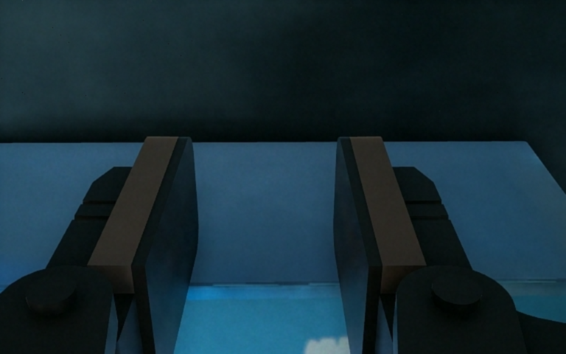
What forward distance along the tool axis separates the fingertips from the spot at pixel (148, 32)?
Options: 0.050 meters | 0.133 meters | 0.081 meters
0.050 meters
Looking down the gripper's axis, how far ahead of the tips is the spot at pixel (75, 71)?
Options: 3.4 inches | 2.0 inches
2.0 inches
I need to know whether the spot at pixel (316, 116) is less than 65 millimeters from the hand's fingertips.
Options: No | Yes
Yes
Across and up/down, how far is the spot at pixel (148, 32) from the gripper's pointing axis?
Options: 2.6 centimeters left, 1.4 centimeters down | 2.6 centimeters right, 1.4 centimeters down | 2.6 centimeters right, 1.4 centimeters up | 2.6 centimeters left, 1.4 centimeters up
2.6 centimeters left, 1.4 centimeters up
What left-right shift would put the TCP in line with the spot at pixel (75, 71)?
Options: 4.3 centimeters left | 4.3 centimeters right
4.3 centimeters left
